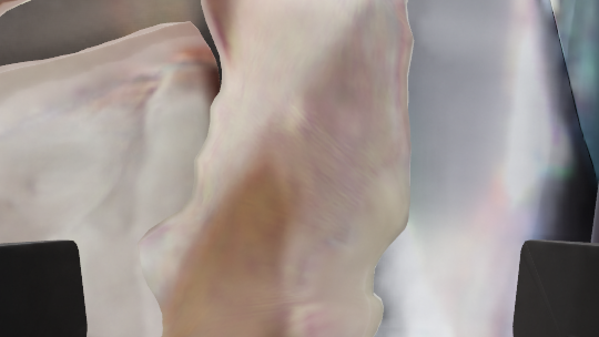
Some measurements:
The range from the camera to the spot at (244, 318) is 5.2 inches.
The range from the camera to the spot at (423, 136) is 6.5 inches.
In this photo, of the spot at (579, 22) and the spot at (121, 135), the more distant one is the spot at (579, 22).
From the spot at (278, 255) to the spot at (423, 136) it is 2.4 inches.
